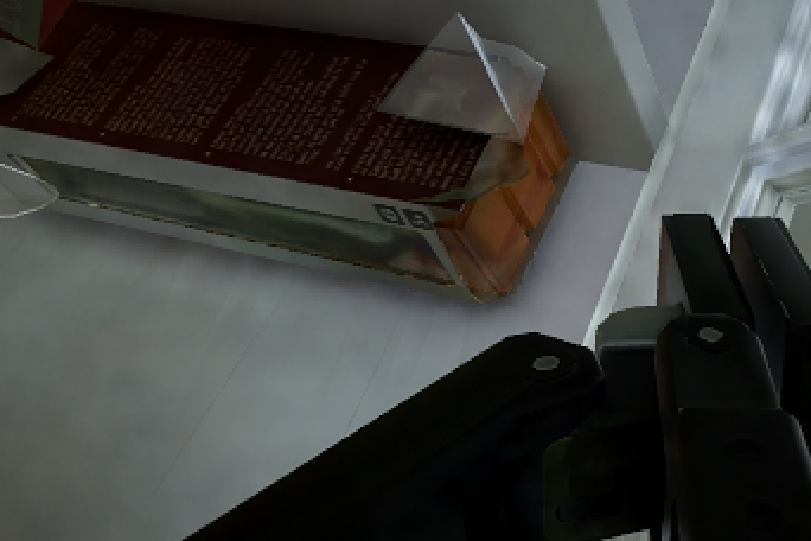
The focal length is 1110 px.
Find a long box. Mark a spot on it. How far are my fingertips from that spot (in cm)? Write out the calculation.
Where the fingertips would meet: pixel (715, 273), depth ≈ 17.3 cm
Long box: pixel (254, 176), depth ≈ 47.9 cm
Forward = object depth - fingertip depth = 47.9 - 17.3 = 30.6 cm
Right of the fingertips ≈ -15.7 cm
Down from the fingertips ≈ -3.0 cm
Straight-line distance = √(forward² + right² + down²) = √(30.6² + (-15.7)² + (-3.0)²) = 34.5 cm
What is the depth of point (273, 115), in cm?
49.6
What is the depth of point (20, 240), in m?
0.623
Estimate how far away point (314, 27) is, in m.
0.523
